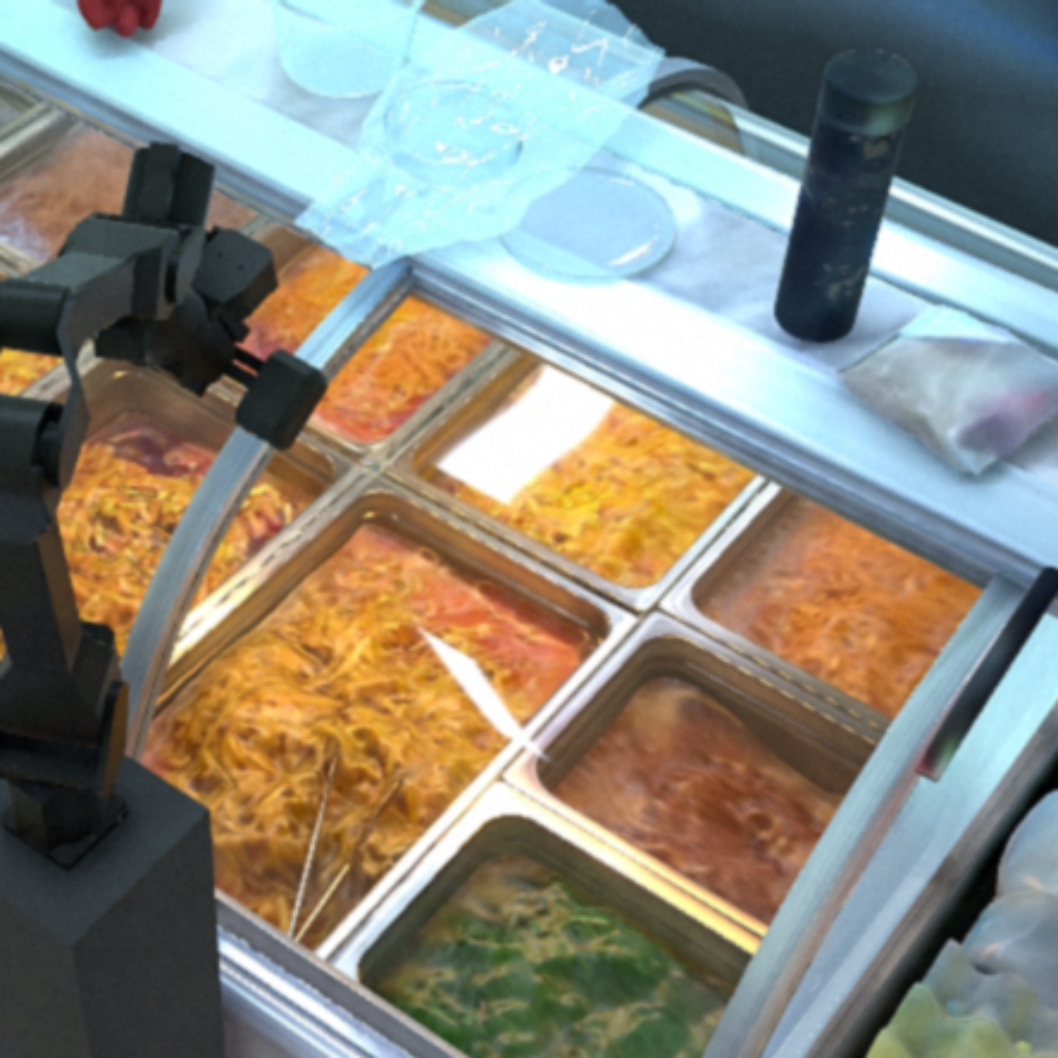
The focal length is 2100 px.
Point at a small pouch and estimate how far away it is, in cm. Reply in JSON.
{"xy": [982, 380], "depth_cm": 153.3}
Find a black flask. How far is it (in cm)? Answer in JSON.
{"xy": [847, 167], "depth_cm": 147.9}
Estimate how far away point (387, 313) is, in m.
1.685
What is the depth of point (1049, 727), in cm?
188.7
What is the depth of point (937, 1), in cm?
314.6
